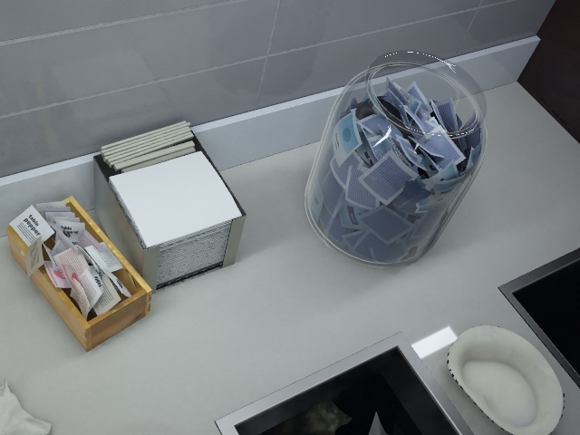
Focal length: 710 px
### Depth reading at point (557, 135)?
131.8 centimetres

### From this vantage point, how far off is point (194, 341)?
91.3 centimetres

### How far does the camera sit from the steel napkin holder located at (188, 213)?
89.5 centimetres

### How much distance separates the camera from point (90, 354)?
87.4 centimetres

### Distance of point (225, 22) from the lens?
88.4 centimetres

